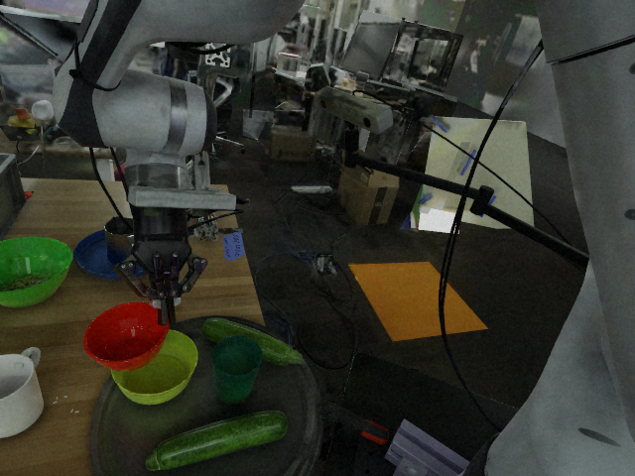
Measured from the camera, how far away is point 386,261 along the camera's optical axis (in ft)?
7.815

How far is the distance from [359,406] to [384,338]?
124.1 centimetres

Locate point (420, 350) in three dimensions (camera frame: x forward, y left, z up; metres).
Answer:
(1.776, -0.501, -0.550)

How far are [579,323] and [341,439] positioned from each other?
396mm

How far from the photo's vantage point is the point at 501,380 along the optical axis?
1.715 meters

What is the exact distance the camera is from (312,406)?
1.917ft

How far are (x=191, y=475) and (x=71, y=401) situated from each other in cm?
21.2

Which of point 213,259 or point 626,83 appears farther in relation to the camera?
point 213,259

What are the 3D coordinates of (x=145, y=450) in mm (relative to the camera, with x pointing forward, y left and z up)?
(489, 232, -286)

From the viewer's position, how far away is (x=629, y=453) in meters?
0.254

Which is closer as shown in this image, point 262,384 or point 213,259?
point 262,384

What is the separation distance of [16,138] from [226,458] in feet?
4.025

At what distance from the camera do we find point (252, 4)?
28.5 cm

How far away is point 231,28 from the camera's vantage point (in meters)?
0.308

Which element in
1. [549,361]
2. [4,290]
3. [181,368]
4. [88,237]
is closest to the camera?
[549,361]

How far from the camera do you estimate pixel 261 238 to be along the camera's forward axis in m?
2.329

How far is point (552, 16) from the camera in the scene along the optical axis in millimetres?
177

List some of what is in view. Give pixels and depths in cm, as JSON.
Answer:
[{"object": "dark green cup", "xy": [232, 357], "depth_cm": 59.0}, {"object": "bright green bowl", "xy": [15, 257], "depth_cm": 69.5}, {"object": "green zucchini", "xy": [194, 444], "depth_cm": 47.3}, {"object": "red bowl", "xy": [131, 343], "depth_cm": 55.0}]
